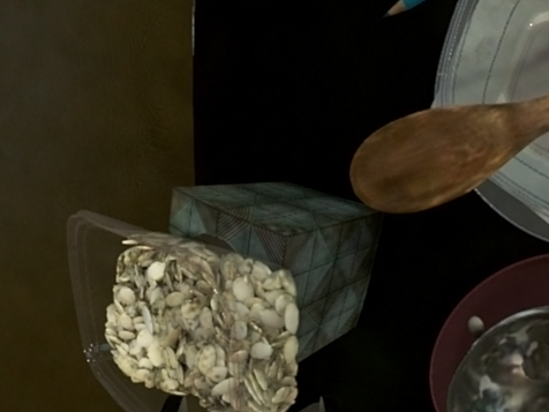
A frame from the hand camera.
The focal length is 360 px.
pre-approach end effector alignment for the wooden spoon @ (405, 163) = right: 3.0 inches, up: 3.8 inches
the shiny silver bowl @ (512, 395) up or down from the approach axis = down
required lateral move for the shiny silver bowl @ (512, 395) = right
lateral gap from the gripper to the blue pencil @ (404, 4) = right: 3.1 inches
